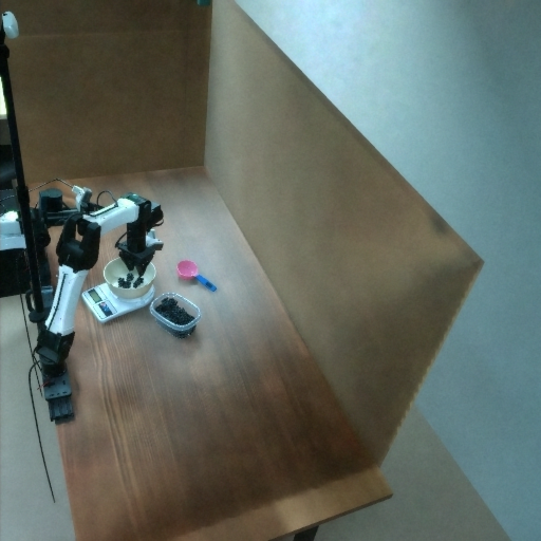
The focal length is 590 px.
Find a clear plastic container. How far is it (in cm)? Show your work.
Location: (197, 314)
Endpoints: (163, 328), (185, 298)
Span in the image = sqrt((185 - 163)^2 + (328 - 298)^2) = 37 px
Actual span: about 12.0 cm
Depth = focal length * actual span / span in the image = 590 * 12.0 / 37 = 191.4 cm
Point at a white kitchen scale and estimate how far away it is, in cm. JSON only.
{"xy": [96, 298], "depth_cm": 194.1}
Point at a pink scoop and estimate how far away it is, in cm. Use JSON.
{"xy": [187, 271], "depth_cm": 211.2}
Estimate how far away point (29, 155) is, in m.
2.342
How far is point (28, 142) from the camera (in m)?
2.307
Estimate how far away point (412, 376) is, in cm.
139.6
